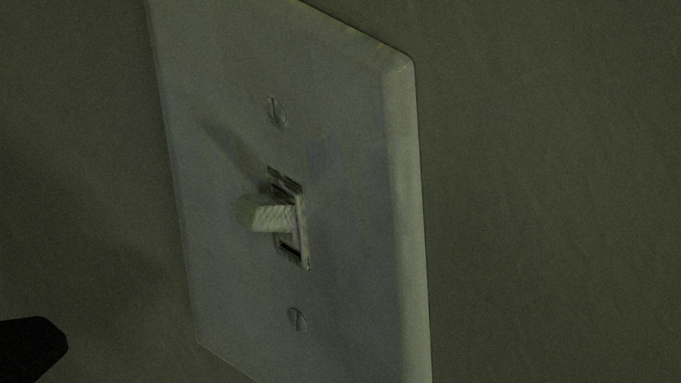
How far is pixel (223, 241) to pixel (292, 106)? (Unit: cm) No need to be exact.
About 6 cm
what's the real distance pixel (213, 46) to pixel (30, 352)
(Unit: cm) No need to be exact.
About 8 cm
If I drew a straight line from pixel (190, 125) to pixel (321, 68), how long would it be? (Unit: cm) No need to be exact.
About 6 cm
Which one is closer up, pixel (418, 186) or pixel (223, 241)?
Pixel (418, 186)
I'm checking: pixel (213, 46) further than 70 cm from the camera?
No
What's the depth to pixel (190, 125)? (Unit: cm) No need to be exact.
About 46 cm
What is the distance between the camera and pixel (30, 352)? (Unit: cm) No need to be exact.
About 44 cm
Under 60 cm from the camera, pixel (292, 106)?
Yes
